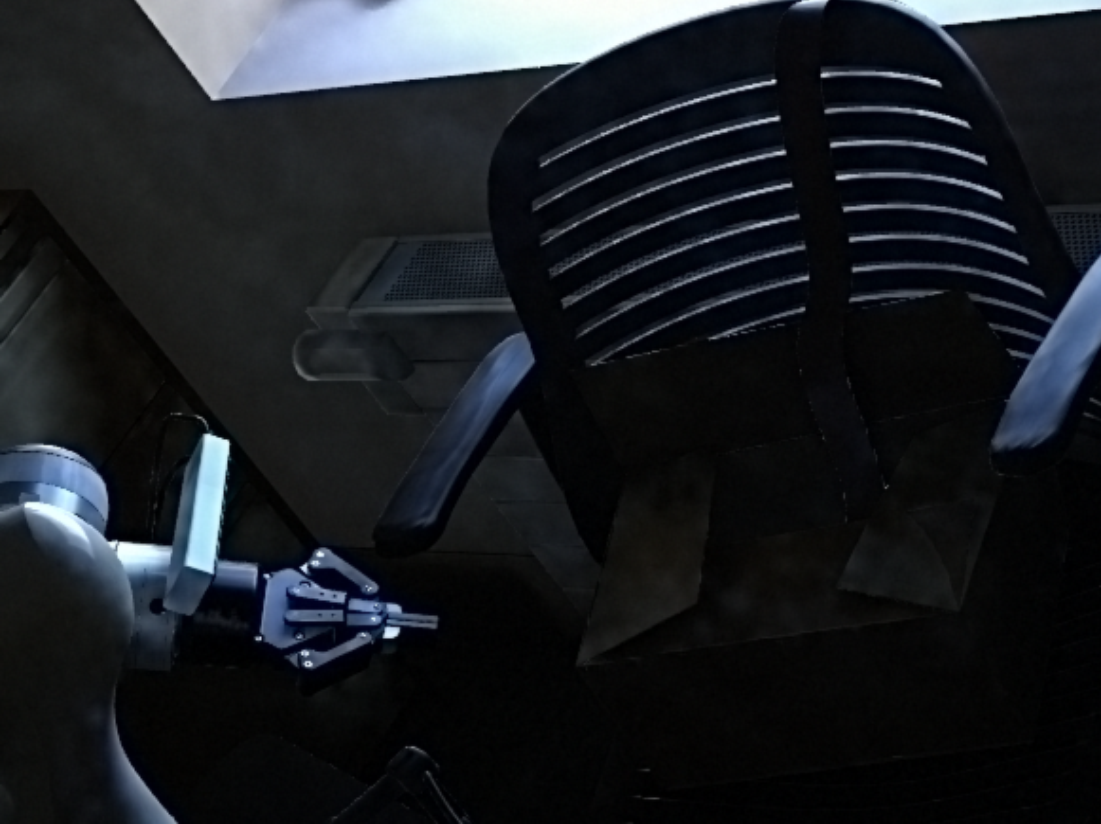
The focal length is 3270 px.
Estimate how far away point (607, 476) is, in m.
2.504
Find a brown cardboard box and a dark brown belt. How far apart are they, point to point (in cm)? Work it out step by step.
Brown cardboard box: pixel (730, 643), depth ≈ 227.2 cm
Dark brown belt: pixel (791, 65), depth ≈ 227.5 cm
Gap in the image plane ≈ 40.5 cm
Depth gap = 227.5 - 227.2 = 0.3 cm
Distance = √(gap in the image plane² + depth gap²) = √(40.5² + 0.3²) = 40.5 cm
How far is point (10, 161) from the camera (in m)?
3.182
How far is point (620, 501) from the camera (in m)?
2.459
